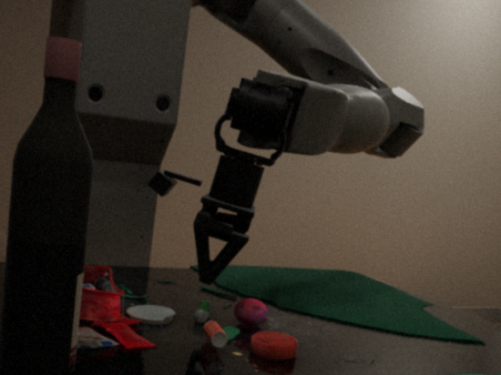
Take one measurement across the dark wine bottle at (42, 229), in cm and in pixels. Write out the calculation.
Real span ≈ 6.7 cm
Edge pixels: (8, 226), (87, 233)
Span in the image = √((87 − 8)² + (233 − 226)²) = 79 px
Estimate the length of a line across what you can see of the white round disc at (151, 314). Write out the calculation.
Real span ≈ 6.0 cm
Edge pixels: (128, 314), (174, 314)
Span in the image = 174 − 128 = 46 px
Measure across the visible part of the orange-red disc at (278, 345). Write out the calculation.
Real span ≈ 5.1 cm
Edge pixels: (250, 345), (296, 345)
Span in the image = 296 − 250 = 46 px
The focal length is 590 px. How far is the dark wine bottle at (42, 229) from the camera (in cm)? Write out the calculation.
Depth = focal length × real span / span in the image = 590 × 6.7 / 79 = 50.0 cm
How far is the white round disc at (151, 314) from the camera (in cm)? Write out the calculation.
Depth = focal length × real span / span in the image = 590 × 6.0 / 46 = 77.0 cm
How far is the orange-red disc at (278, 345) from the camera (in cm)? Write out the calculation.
Depth = focal length × real span / span in the image = 590 × 5.1 / 46 = 65.4 cm
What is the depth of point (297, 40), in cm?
107.8
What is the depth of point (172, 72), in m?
1.02
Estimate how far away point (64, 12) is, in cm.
112.1
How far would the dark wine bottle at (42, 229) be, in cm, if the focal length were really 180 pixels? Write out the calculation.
Depth = focal length × real span / span in the image = 180 × 6.7 / 79 = 15.3 cm
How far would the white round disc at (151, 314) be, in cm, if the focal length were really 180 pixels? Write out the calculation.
Depth = focal length × real span / span in the image = 180 × 6.0 / 46 = 23.5 cm
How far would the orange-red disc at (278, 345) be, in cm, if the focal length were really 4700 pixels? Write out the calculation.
Depth = focal length × real span / span in the image = 4700 × 5.1 / 46 = 521.1 cm
